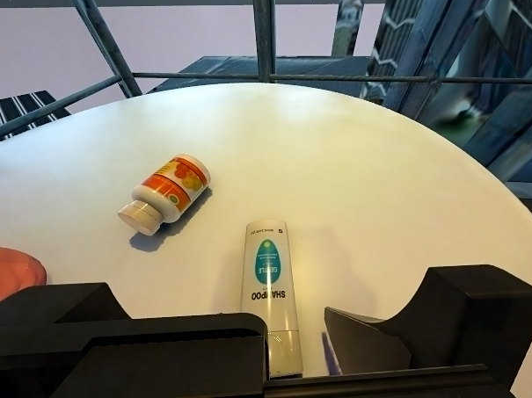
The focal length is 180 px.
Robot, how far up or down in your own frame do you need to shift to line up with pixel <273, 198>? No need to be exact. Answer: up 5cm
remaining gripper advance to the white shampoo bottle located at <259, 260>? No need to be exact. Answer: 4cm
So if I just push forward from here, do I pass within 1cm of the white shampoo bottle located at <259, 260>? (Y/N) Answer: N
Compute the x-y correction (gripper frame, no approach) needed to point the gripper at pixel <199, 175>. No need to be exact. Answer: left 9cm, up 8cm
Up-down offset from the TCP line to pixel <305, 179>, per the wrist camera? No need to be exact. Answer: up 7cm
